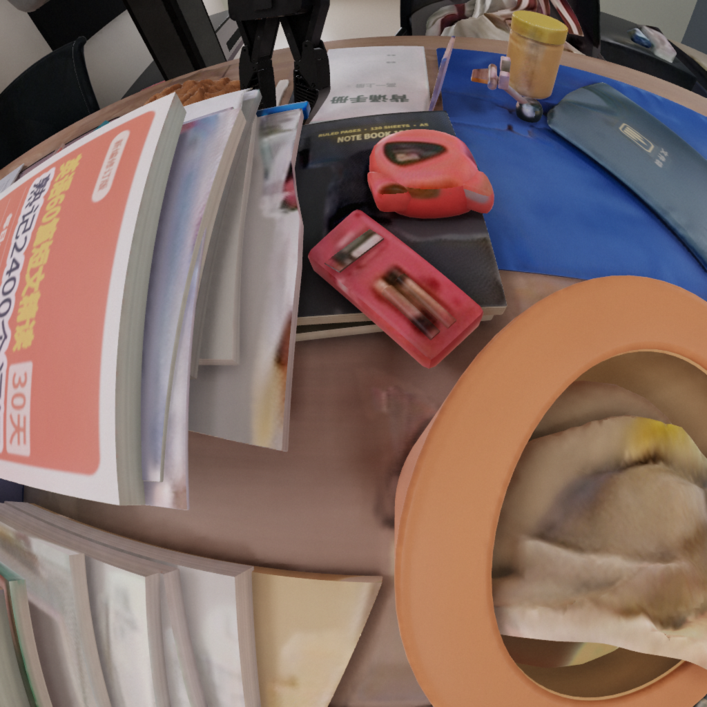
1. Along the viewing direction, how far away is the red rectangular box @ (424, 326)?
18.3 cm
2. Tell me how far it is between the red tape measure @ (406, 186) and the dark teal pouch @ (659, 161).
34.0 cm
3. How much farther from the viewer is the dark teal pouch @ (659, 161) than the red tape measure @ (406, 186)?
5.7 cm
4. does the camera sit more than 9 cm from the point at (255, 167)
Reply YES or NO.
YES
5. Range to the point at (131, 500)?
9.9 cm
6. the depth at the point at (682, 531)?
6.9 cm
7. Give the depth of the point at (138, 694) relative to the camera.
11.4 cm
8. Which of these is closer to the viewer: the point at (488, 304) or the point at (520, 341)?
the point at (520, 341)
